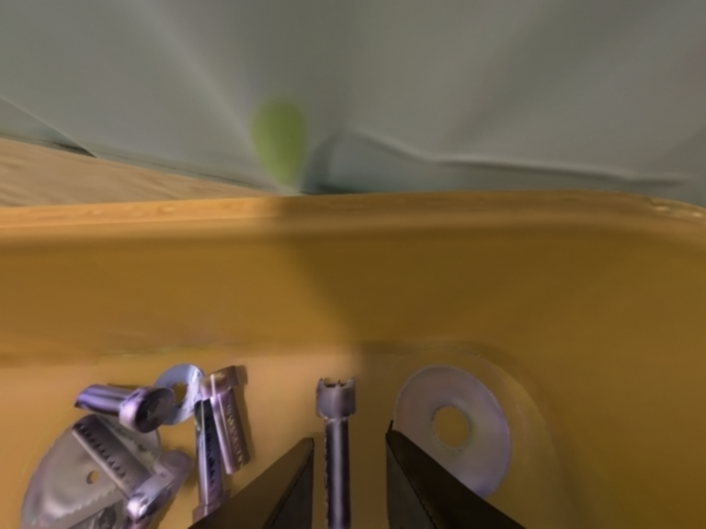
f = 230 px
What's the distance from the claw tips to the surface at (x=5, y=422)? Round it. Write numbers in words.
Ten centimetres
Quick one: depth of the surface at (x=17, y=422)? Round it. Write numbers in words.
Seven centimetres
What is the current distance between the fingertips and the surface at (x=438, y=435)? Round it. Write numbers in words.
Three centimetres
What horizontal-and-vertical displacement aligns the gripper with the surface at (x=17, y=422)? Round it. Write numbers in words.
Left ten centimetres, then up zero centimetres
